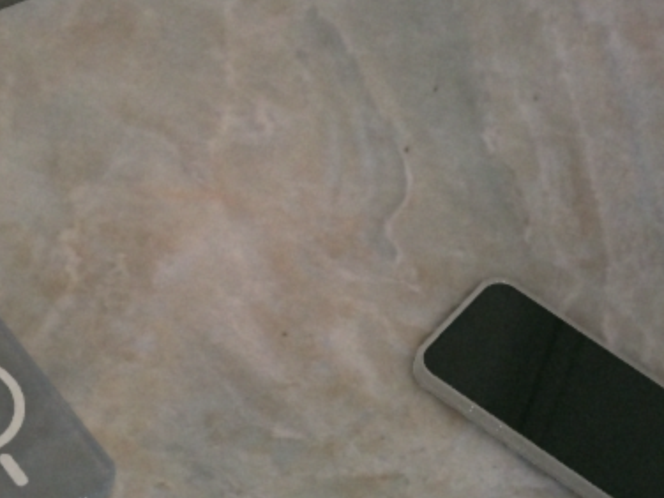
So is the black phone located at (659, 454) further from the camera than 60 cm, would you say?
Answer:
Yes.
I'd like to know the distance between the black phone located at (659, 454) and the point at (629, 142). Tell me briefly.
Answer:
Best guess: 20 cm.
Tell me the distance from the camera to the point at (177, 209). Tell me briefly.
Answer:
Approximately 150 cm.
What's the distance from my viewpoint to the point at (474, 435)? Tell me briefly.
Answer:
Somewhere near 144 cm.
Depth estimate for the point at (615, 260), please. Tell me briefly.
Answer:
151 cm.
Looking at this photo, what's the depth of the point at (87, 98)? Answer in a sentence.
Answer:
I'd say 153 cm.
